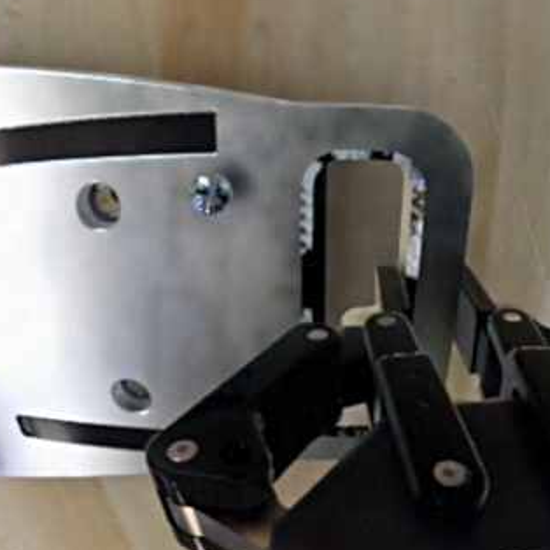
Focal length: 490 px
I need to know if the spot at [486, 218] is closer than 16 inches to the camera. yes
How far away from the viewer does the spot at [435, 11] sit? 16.0 centimetres
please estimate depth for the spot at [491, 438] 8.2 centimetres
